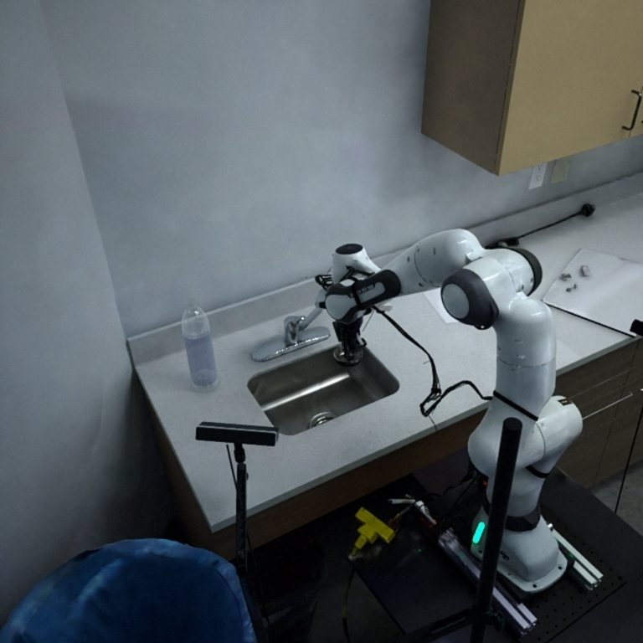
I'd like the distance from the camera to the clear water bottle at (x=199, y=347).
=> 5.8 ft.
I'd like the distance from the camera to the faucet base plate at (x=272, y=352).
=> 6.4 ft.
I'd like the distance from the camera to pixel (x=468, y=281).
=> 4.0 ft.
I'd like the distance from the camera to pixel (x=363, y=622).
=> 7.3 ft.
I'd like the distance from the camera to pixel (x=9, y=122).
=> 4.3 ft.
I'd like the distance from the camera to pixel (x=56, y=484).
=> 5.5 ft.
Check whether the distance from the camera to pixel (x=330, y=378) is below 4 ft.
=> No.
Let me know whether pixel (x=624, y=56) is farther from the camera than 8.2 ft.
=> No.
